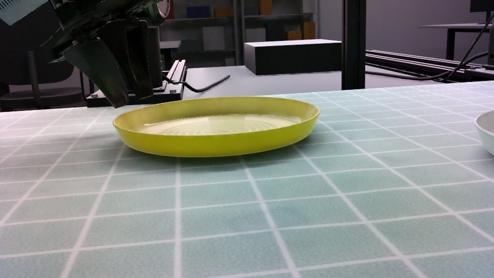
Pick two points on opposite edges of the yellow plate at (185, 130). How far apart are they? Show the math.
Actual size ≈ 15.9 cm
Opposite edges: (117, 133), (316, 120)
Size in the image = √((316 − 117)² + (133 − 120)²) = 199 px
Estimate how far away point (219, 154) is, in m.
0.349
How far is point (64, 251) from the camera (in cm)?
21.9
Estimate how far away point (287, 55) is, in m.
1.144
